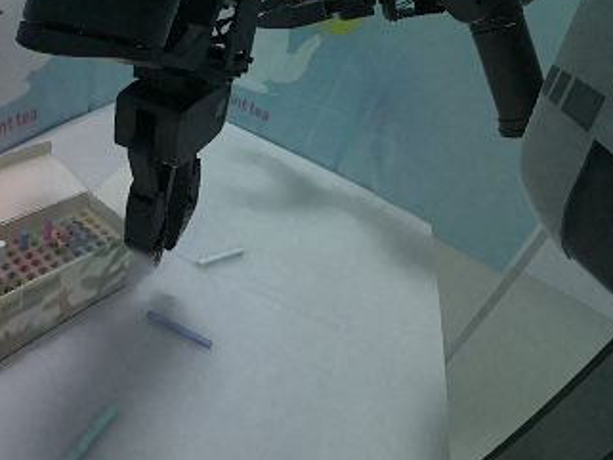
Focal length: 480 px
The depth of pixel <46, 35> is 18 centimeters.
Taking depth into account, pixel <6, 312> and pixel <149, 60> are 25 centimeters apart.
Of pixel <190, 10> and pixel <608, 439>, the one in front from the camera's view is pixel <190, 10>.
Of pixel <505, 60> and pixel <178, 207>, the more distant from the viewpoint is pixel <505, 60>.
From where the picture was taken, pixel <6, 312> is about 33 centimeters away.
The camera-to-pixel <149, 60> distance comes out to 21 centimeters.
